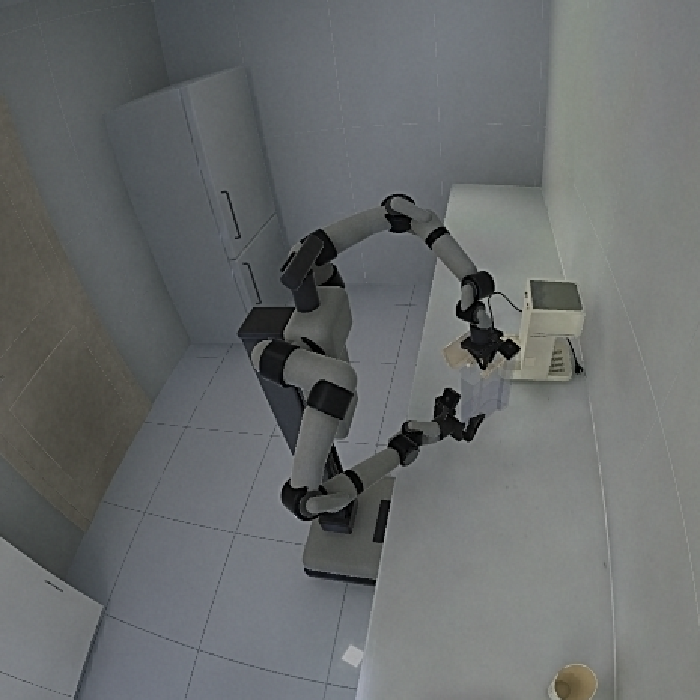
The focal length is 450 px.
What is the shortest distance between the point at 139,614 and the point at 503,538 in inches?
70.34

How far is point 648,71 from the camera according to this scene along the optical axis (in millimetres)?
697

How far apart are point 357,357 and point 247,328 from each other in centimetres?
173.1

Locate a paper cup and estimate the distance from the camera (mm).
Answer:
(563, 690), 675 mm

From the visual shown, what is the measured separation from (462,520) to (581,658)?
46.4 cm

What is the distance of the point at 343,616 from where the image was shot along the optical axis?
5.342 feet

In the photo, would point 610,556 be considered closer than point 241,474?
Yes

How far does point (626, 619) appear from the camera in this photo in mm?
692

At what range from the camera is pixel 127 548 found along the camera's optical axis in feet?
6.664

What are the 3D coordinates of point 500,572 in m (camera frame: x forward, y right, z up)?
(0.930, 0.346, -0.529)

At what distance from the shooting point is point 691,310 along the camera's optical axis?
0.590 m

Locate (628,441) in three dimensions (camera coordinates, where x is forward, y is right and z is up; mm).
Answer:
(871, 633, -204)

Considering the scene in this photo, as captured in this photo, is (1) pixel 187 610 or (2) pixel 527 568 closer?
(2) pixel 527 568

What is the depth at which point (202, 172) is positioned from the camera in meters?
2.252

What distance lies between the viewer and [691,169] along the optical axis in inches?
22.19

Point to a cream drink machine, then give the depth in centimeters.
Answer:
(557, 301), 121.0 centimeters

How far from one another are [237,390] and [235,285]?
0.651 meters

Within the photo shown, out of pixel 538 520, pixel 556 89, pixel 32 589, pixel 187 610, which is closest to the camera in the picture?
pixel 538 520

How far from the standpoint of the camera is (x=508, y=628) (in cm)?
82.3
